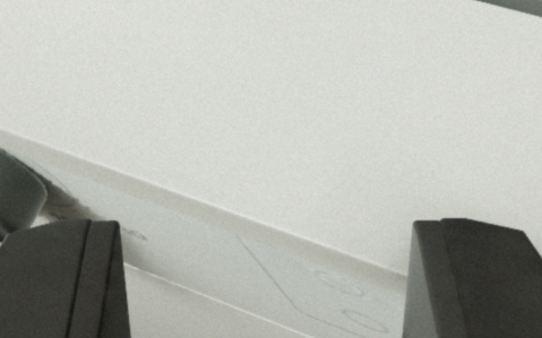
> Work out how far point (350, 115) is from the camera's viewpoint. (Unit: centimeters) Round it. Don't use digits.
nineteen centimetres
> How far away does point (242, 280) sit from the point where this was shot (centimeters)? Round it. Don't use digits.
twenty-eight centimetres
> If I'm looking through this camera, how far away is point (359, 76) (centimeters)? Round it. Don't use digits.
nineteen centimetres
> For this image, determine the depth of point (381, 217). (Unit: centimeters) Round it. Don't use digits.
eighteen centimetres
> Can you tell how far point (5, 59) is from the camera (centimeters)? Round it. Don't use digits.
twenty-one centimetres
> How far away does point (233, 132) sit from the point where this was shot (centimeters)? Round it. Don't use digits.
nineteen centimetres
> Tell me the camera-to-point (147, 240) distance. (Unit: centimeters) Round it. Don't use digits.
twenty-nine centimetres
